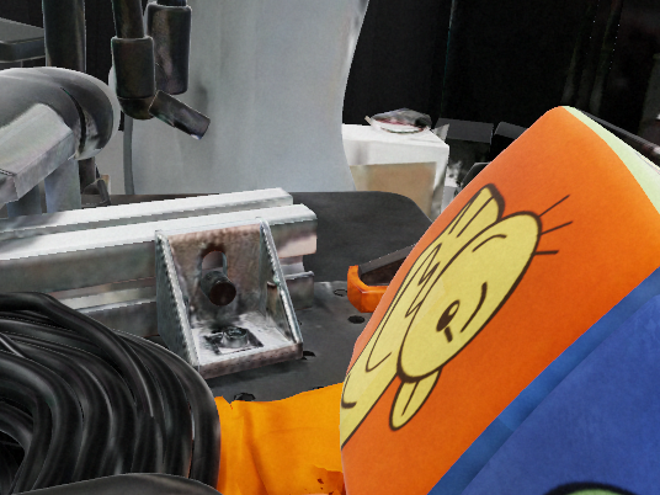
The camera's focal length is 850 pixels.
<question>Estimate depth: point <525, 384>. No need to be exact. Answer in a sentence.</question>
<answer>In this image, the depth of point <525, 384> is roughly 12 centimetres.</answer>
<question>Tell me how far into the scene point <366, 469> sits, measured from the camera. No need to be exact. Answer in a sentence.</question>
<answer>Point <366, 469> is at a depth of 15 centimetres.</answer>
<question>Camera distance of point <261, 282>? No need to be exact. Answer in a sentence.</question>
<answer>Point <261, 282> has a depth from the camera of 31 centimetres.</answer>
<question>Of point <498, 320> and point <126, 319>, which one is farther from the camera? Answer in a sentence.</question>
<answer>Ranking point <126, 319> and point <498, 320> by depth, the farther comes out as point <126, 319>.</answer>
